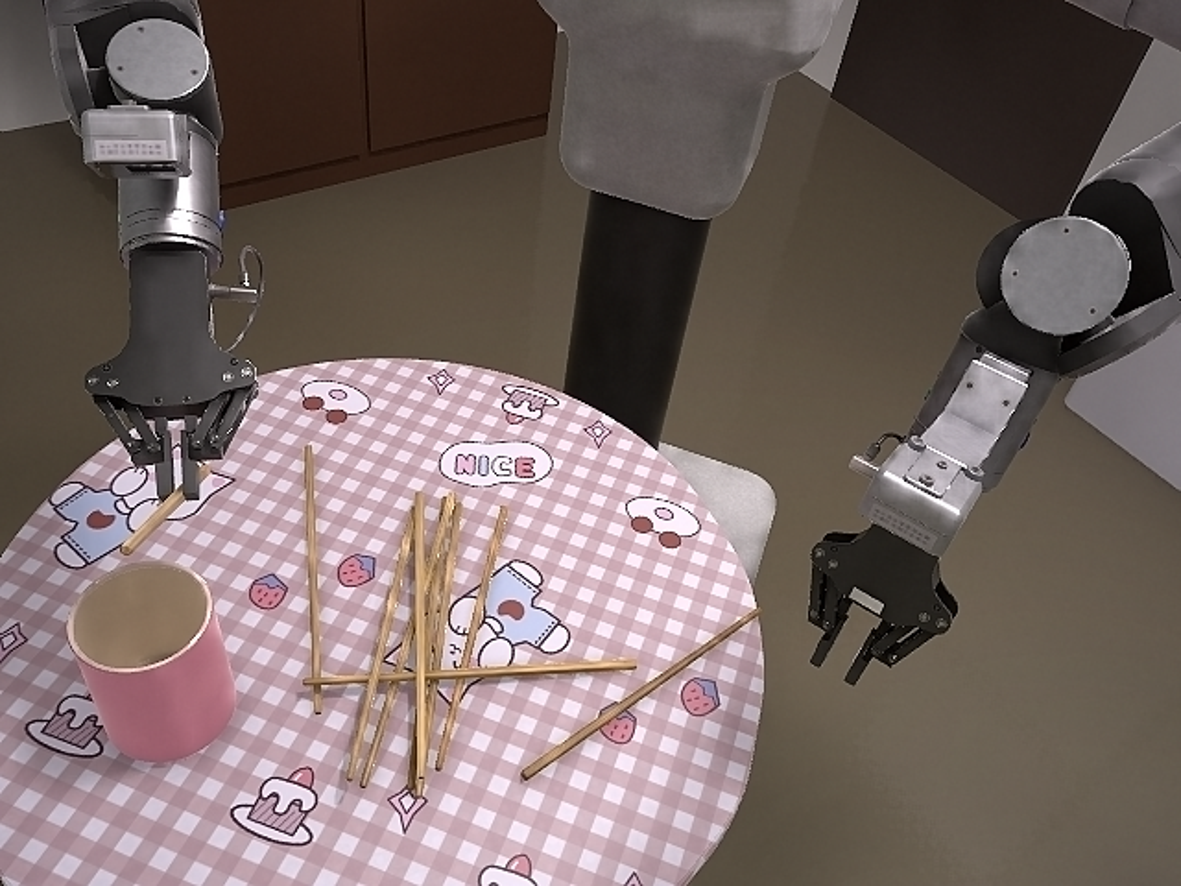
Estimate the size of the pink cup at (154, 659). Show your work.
True size ≈ 13.3 cm
Edges: (123, 566), (186, 756)
Size in the image = √((186 - 123)² + (756 - 566)²) = 200 px
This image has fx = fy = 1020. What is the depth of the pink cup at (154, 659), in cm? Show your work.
Depth = focal length × true size / size in the image = 1020 × 13.3 / 200 = 67.8 cm
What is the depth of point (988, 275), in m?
0.552
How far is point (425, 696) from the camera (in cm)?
72.9
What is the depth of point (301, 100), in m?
2.333
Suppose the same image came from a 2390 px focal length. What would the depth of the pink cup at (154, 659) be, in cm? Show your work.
Depth = focal length × true size / size in the image = 2390 × 13.3 / 200 = 158.9 cm
